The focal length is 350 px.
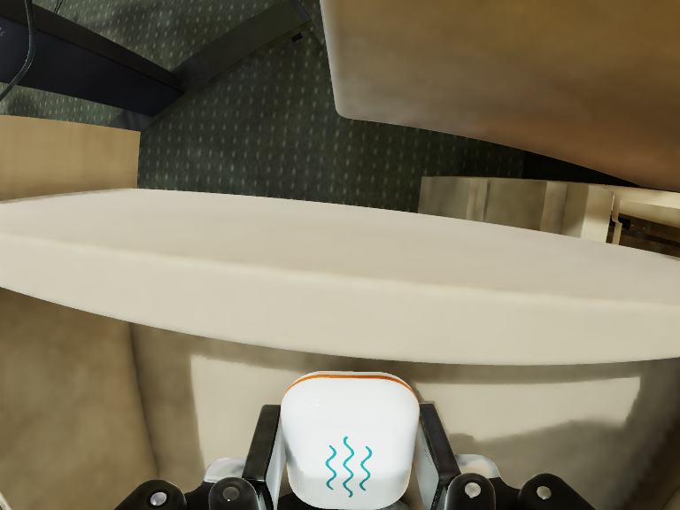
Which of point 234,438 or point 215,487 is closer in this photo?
point 215,487

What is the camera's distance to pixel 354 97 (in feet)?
1.30

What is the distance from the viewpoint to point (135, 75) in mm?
401

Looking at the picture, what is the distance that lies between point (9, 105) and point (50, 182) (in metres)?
1.09

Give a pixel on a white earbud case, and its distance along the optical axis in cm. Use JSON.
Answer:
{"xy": [369, 466], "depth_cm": 9.7}

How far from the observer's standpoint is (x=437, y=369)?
134mm

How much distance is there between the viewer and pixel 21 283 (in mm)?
33

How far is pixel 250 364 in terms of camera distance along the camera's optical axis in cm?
13.5

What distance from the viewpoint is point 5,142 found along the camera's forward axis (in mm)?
64

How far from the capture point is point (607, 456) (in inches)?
5.80

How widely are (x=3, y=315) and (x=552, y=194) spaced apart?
25.4cm

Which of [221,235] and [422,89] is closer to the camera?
[221,235]

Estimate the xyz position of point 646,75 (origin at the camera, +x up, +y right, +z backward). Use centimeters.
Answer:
(11.2, 19.2, -13.8)

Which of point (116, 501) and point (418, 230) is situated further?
point (116, 501)

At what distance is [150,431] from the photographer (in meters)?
0.15

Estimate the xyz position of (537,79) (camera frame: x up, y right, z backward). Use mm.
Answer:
(134, 151, -215)

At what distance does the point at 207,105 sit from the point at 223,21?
190 mm

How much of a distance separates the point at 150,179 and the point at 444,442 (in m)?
0.76
